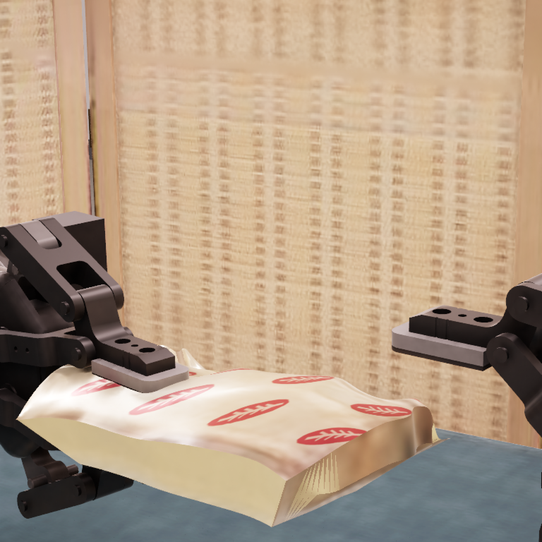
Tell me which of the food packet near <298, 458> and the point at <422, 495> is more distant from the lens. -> The point at <422, 495> is further.
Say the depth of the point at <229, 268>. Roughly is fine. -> It's 1.5 meters away.
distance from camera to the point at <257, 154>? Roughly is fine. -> It's about 1.4 meters away.
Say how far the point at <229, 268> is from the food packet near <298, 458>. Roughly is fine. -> My estimate is 1.0 meters.
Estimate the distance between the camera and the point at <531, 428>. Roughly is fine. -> Around 1.3 meters.
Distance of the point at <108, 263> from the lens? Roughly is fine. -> Close to 1.6 meters.
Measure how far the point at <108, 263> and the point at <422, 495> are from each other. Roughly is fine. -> That's roughly 0.7 meters.
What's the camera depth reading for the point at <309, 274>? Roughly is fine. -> That's 1.4 meters.
